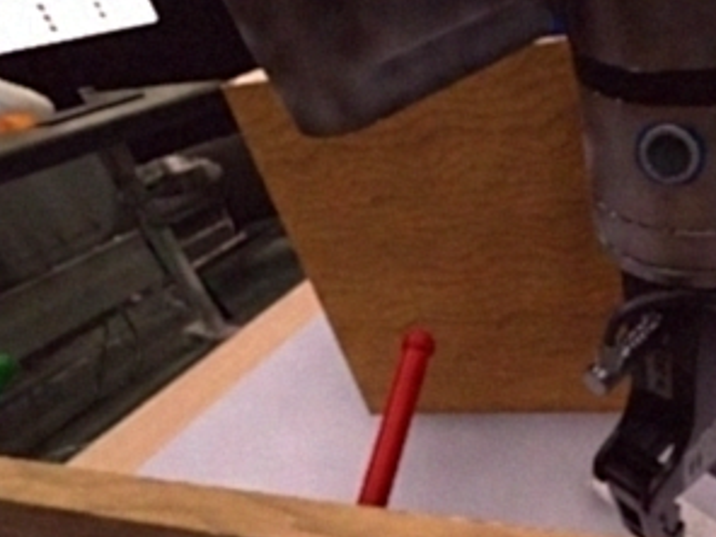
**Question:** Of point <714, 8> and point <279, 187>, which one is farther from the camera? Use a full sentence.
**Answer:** Of the two, point <279, 187> and point <714, 8>, the farther is point <279, 187>.

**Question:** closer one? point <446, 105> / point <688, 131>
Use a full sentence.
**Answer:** From the camera's viewpoint, the closer of point <446, 105> and point <688, 131> is point <688, 131>.

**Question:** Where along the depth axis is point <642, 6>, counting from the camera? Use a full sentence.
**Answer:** From the viewpoint of this photo, point <642, 6> is 91 millimeters away.

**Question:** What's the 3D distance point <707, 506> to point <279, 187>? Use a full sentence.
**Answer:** Point <707, 506> and point <279, 187> are 290 millimeters apart.

